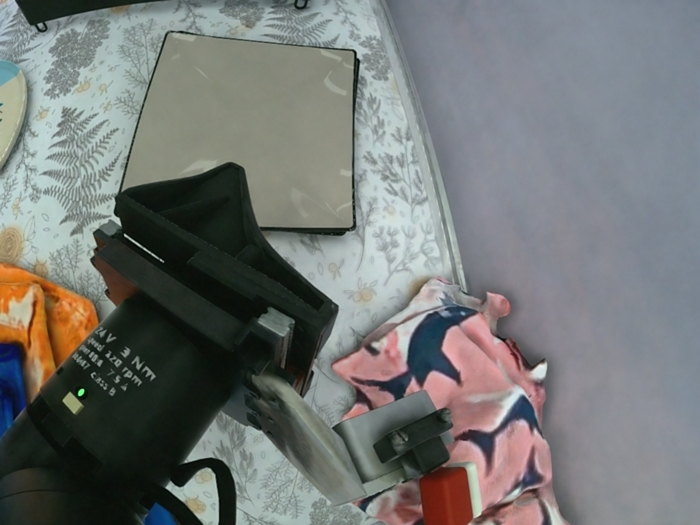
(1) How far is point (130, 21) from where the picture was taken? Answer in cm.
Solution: 29.9
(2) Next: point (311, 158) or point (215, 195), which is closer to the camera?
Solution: point (215, 195)
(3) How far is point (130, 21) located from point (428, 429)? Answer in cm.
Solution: 50.9
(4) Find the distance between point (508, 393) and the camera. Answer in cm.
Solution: 24.0
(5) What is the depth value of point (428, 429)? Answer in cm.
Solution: 9.7
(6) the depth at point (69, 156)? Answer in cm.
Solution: 26.4
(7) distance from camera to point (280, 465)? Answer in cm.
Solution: 28.8
